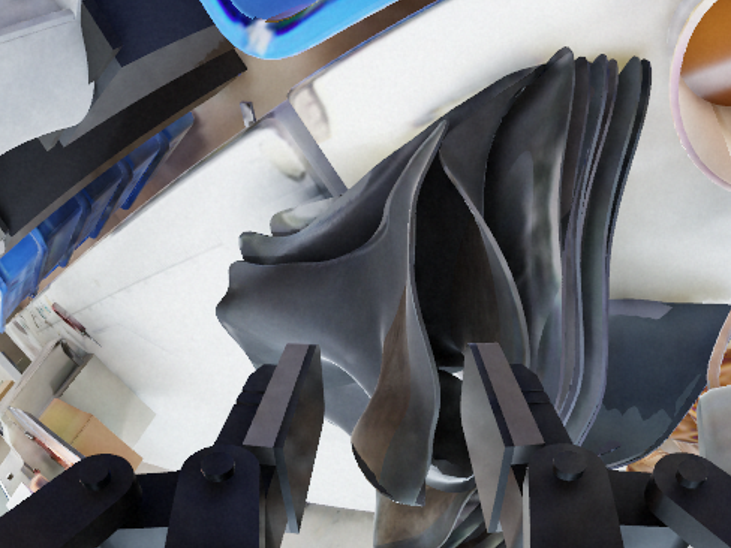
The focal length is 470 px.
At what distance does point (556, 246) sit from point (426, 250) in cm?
8.3

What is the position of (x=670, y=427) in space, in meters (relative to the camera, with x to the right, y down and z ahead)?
(0.134, 0.071, 0.169)

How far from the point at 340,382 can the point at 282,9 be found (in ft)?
0.73

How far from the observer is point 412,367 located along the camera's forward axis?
16.0 cm

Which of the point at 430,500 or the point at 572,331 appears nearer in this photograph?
the point at 572,331

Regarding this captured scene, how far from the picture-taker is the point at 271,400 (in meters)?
0.08

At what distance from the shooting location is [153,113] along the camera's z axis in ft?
2.58

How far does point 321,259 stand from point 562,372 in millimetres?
149

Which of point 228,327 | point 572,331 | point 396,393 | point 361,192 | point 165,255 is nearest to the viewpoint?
point 572,331

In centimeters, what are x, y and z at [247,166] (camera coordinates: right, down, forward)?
(-7.6, -6.8, 28.7)

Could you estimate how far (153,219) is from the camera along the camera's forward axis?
365 millimetres

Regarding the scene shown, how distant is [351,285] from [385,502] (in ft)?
0.73

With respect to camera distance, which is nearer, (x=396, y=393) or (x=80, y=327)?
(x=396, y=393)

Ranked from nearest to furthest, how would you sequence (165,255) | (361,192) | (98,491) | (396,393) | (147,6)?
(98,491) → (396,393) → (361,192) → (147,6) → (165,255)

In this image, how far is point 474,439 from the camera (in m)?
0.09

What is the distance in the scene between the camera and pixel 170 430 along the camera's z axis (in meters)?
0.79

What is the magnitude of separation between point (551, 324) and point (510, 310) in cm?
1.6

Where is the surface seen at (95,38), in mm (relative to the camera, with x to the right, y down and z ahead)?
(-186, -155, 250)

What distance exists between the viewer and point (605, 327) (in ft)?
0.43

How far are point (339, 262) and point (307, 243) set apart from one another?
0.03 m

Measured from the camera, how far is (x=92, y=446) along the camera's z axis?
52.0 centimetres

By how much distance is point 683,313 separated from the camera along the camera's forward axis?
0.22 meters

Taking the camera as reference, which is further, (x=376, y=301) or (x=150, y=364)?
(x=150, y=364)
